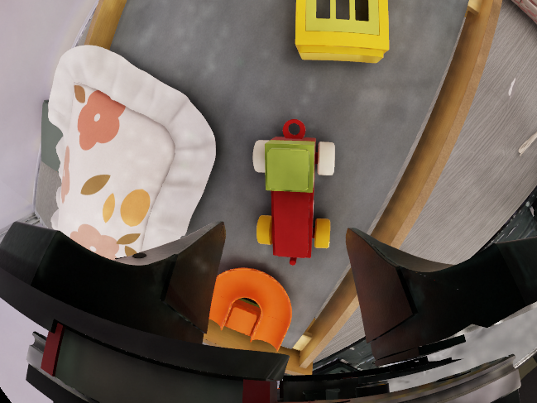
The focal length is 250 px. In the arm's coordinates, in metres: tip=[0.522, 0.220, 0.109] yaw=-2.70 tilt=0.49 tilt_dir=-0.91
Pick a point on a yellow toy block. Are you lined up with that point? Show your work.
Yellow toy block: pixel (335, 47)
Spot straight below the gripper: (296, 196)
Offset right in the picture ≈ 0.024 m
Offset up in the picture ≈ 0.106 m
Picture right, in the arm's axes = (cos(yaw), sin(yaw)) = (cos(-2.70), sin(-2.70)) = (-0.904, -0.427)
Picture up, in the arm's axes = (-sin(yaw), cos(yaw)) = (0.427, -0.904)
Move = offset right · picture right + offset up · picture up = 0.024 · (-0.904, -0.427) + 0.106 · (0.427, -0.904) = (0.024, -0.106) m
Goal = tip + move = (0.522, 0.220) + (0.024, -0.106) = (0.546, 0.114) m
Length of the move = √(0.024² + (-0.106)²) = 0.109 m
Lined up (within 0.02 m)? 0.109 ≥ 0.02, so no
